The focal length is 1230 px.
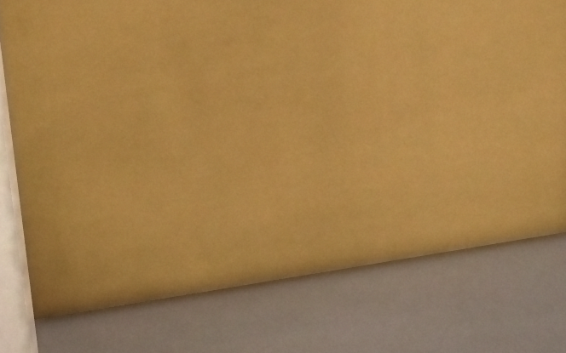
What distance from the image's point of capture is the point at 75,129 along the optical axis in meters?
0.269

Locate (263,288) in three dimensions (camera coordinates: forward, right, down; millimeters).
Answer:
(292, -5, 27)

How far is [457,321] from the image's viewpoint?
26.6cm

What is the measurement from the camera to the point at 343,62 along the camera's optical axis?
28.4 cm

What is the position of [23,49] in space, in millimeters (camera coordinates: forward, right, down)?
(261, -56, -27)

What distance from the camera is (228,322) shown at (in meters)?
0.273

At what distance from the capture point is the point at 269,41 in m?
0.277

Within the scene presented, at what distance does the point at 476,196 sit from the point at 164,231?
7.9 centimetres

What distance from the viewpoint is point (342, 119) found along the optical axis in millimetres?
288

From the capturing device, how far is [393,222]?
30.2 centimetres

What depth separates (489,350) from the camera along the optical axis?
0.824 ft

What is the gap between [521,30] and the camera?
296 mm

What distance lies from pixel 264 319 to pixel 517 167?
0.258 feet

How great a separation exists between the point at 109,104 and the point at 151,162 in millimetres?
17

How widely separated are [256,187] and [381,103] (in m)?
0.036

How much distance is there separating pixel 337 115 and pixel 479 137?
0.038 m

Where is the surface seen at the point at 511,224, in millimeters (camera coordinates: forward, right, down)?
(313, 58, 12)
